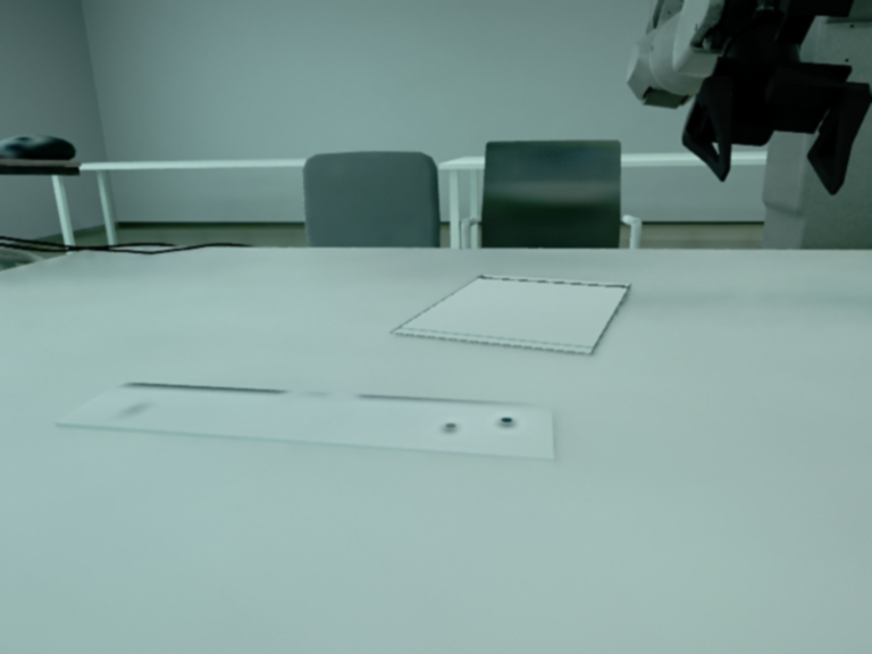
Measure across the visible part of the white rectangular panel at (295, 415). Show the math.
True size ≈ 29.6 cm
Opposite edges: (89, 401), (552, 433)
Size in pixels = √((552 − 89)² + (433 − 401)²) = 464 px
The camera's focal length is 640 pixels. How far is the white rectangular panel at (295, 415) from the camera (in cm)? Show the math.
Distance = focal length × true size / size in pixels = 640 × 29.6 / 464 = 40.8 cm
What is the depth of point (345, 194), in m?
2.058
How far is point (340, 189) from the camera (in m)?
2.056
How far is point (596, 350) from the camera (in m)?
0.497
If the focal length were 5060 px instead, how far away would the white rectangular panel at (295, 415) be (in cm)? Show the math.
Distance = focal length × true size / size in pixels = 5060 × 29.6 / 464 = 322.8 cm
